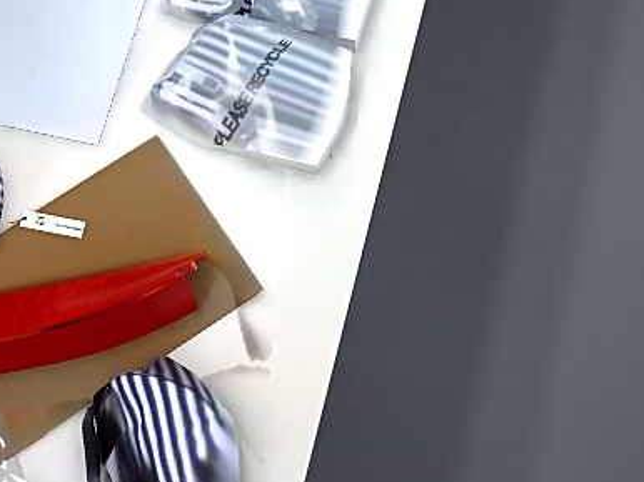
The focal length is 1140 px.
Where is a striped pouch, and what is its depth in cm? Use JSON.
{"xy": [187, 476], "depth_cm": 179.0}
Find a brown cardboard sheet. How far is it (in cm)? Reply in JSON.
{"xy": [150, 215], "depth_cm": 200.4}
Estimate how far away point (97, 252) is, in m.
1.982
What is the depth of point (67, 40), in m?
2.107
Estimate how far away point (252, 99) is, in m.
2.002
